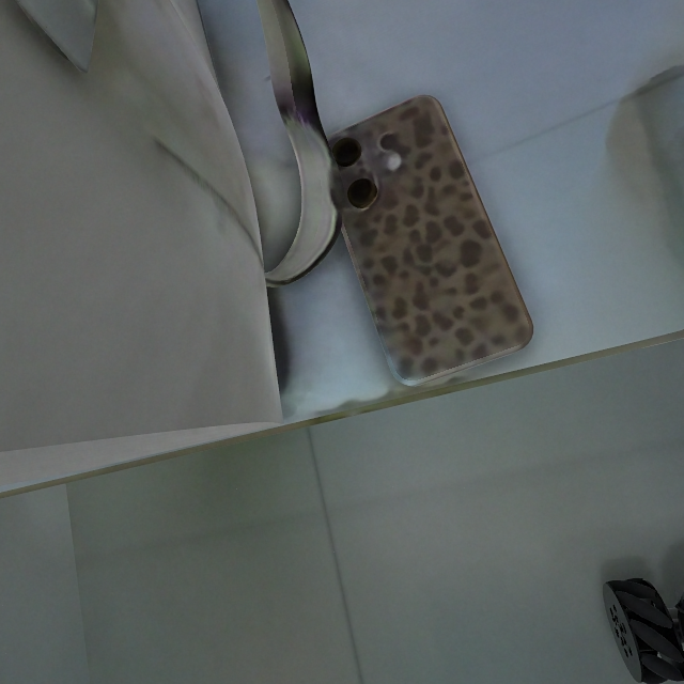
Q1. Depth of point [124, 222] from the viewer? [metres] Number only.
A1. 0.108

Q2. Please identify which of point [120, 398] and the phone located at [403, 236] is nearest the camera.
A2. point [120, 398]

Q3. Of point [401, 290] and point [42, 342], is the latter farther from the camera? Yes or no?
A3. no

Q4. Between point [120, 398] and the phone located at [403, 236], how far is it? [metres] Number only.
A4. 0.184

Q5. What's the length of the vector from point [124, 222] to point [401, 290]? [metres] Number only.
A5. 0.161

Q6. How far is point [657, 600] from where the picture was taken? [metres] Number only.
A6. 0.758

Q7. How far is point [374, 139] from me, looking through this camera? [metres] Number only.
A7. 0.260

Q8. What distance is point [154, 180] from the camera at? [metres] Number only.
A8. 0.121

